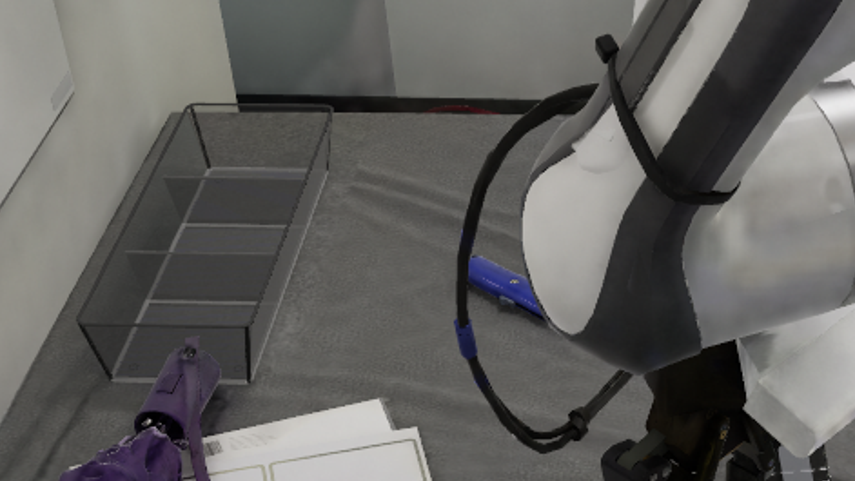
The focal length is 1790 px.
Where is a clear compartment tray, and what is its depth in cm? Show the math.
Position in the image: (200, 255)
Edges: (131, 211), (291, 269)
Apparent size = sqrt((291 - 131)^2 + (269 - 211)^2) = 170 px
Physical size ≈ 13.1 cm
Depth = focal length * physical size / apparent size = 1790 * 13.1 / 170 = 137.9 cm
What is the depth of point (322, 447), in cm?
126.0
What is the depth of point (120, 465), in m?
1.154
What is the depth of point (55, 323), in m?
1.385
